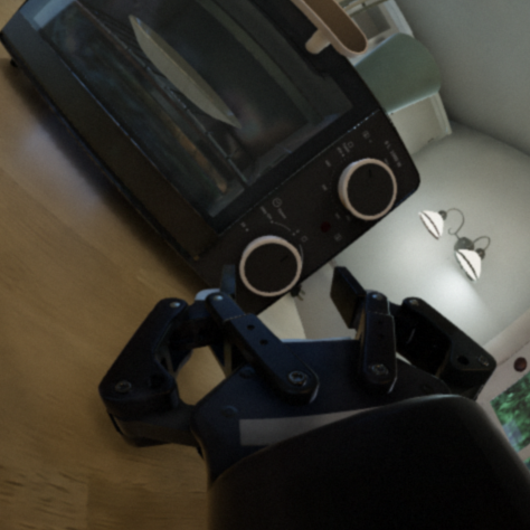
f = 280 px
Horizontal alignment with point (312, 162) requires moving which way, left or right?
My answer: right.

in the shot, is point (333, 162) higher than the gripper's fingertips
Yes.

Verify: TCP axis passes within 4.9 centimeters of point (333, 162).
No

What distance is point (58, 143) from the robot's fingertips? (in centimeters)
20.6 centimeters, roughly.

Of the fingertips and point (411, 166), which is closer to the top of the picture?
Point (411, 166) is closer to the top edge than the fingertips.

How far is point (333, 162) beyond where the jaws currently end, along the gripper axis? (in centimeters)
3.8 centimeters ahead.

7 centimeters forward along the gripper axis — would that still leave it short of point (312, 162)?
No

